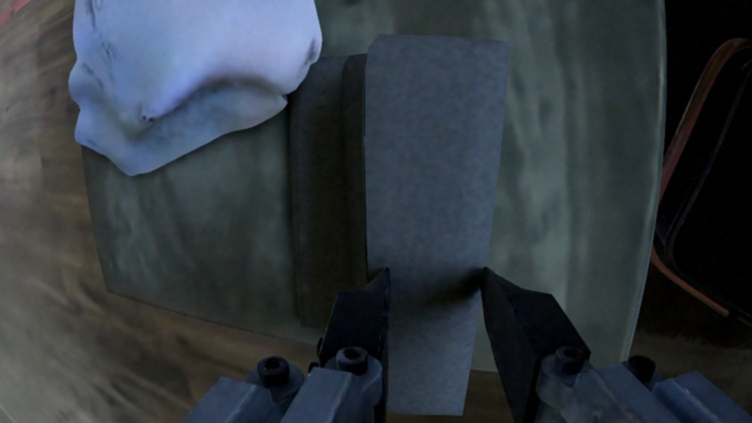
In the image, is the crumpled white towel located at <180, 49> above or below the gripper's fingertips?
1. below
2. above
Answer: 2
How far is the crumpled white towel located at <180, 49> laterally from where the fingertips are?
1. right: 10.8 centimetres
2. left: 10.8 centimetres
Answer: 2
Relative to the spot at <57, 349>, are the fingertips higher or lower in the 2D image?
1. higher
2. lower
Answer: 1
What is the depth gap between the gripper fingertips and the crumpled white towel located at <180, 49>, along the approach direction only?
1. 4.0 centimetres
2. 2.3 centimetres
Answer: 1
